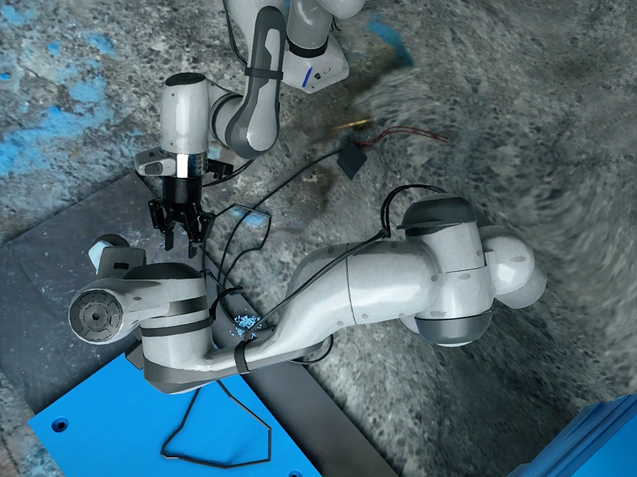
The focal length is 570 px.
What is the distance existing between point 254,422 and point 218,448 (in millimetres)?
86

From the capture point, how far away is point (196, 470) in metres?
1.11

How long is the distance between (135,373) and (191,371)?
454 millimetres

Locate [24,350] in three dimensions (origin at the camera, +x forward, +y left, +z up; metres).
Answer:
(1.163, 0.596, -0.228)

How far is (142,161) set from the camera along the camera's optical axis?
3.373 feet

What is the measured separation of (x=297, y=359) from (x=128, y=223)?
0.50 m

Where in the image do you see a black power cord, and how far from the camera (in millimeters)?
(269, 433), 1051 millimeters

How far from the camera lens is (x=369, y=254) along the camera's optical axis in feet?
2.38

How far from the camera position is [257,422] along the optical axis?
117.5 centimetres

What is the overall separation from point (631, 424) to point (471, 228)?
0.36 meters

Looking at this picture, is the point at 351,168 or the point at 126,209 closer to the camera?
the point at 126,209

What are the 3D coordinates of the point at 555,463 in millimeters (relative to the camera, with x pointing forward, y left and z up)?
(830, -344, -326)

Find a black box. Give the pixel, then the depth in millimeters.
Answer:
(353, 158), 1516 millimeters

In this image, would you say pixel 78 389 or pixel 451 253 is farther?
pixel 78 389

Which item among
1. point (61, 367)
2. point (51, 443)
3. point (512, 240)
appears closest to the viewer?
point (512, 240)

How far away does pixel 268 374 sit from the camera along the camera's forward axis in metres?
1.25

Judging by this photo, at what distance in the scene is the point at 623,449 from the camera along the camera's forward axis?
2.609ft

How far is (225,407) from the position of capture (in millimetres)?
1175

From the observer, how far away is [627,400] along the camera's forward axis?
2.902ft
